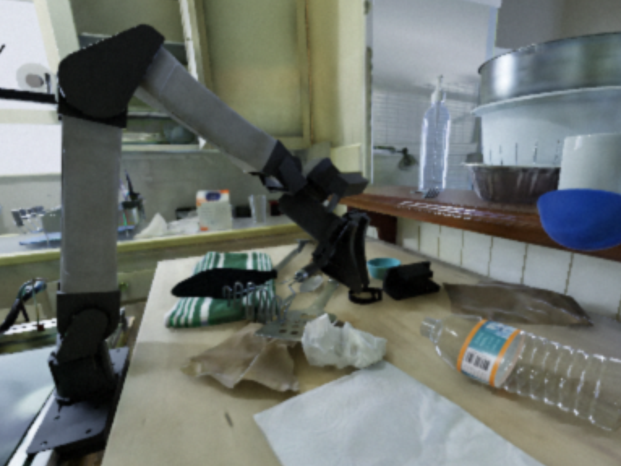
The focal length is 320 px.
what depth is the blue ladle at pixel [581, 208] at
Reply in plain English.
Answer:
About 27.7 cm.
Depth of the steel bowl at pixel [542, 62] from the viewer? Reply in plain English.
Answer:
48.9 cm from the camera.
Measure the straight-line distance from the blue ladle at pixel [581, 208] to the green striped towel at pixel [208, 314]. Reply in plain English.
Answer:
The distance is about 47.6 cm.
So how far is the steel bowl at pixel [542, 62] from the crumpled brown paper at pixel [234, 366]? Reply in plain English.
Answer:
Best guess: 60.8 cm.
